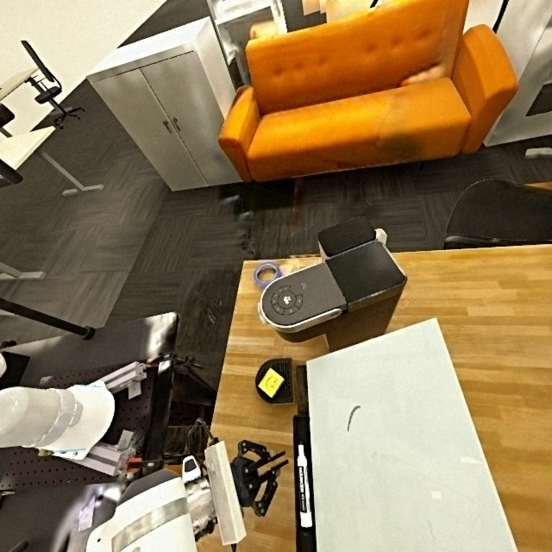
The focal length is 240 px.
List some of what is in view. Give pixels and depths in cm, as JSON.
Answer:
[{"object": "blue tape roll", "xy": [270, 265], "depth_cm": 92.3}, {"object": "whiteboard", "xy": [373, 400], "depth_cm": 36.1}, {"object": "small table stand", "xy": [302, 408], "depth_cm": 50.3}, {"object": "pen", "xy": [303, 462], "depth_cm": 44.2}, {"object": "coffee machine drip tray", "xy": [285, 392], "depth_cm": 68.0}, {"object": "container", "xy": [357, 229], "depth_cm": 55.5}]

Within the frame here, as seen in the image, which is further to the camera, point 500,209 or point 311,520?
point 500,209

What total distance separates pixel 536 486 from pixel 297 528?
0.508 m

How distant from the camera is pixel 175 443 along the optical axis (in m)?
1.401

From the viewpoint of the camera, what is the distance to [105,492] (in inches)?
24.85

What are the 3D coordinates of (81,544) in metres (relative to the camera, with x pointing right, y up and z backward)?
(-0.468, -0.646, -0.587)

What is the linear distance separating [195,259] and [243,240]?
1.472 ft

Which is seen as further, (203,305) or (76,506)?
(203,305)

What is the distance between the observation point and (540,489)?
19.61 inches

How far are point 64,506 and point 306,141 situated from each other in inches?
84.07

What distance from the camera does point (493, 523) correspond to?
0.718ft

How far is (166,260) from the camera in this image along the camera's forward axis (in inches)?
85.79

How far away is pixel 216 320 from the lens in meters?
1.743

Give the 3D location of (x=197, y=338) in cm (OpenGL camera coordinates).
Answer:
(-55.2, -43.7, -170.7)

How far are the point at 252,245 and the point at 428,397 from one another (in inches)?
71.14

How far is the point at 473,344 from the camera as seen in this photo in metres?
0.653

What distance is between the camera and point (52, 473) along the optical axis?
26.61 inches

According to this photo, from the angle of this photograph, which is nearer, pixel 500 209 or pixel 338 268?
pixel 338 268
